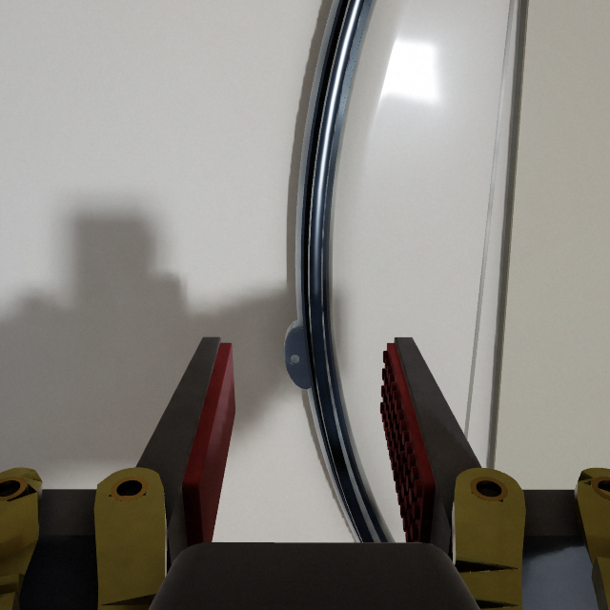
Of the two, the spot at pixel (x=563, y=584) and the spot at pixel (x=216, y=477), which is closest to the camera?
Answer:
spot at pixel (x=563, y=584)
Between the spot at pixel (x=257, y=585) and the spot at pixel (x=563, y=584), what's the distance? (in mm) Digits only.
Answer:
78
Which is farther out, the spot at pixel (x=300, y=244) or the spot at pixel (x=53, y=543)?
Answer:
spot at pixel (x=300, y=244)
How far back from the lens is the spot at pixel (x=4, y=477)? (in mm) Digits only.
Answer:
105
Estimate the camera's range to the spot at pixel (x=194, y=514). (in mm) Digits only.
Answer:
114
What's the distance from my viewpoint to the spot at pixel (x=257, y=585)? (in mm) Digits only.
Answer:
45
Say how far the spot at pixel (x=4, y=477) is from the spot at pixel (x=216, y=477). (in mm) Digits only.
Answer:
44
